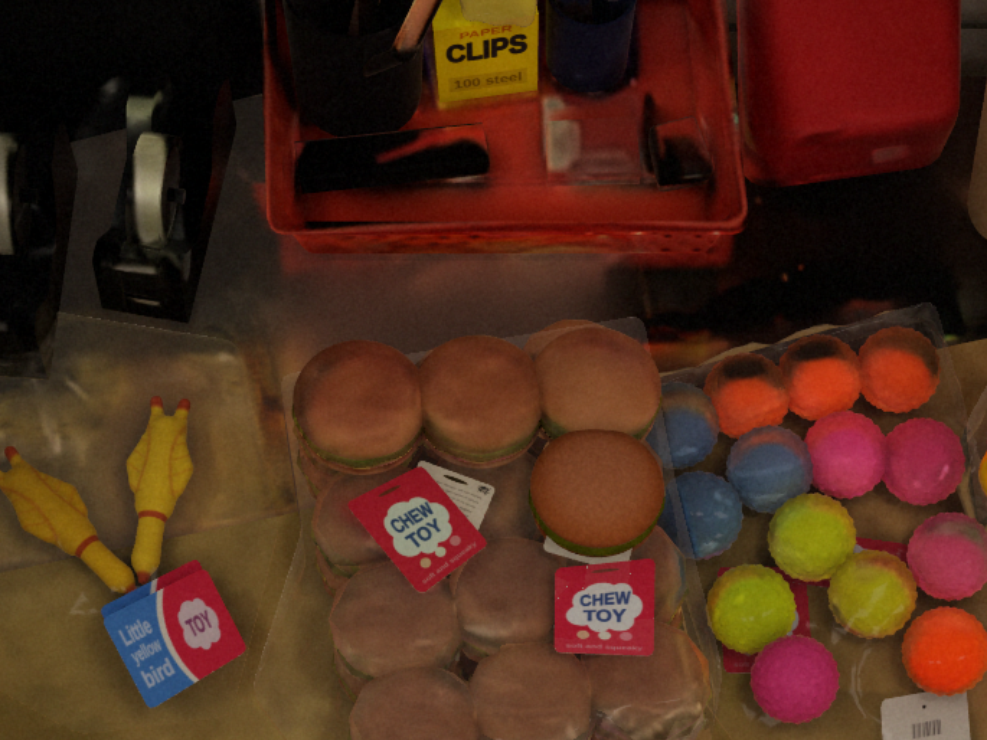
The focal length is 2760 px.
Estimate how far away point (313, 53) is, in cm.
194.4
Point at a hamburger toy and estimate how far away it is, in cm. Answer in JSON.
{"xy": [346, 390], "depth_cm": 180.2}
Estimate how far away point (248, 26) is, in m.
1.965
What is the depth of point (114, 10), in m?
1.892
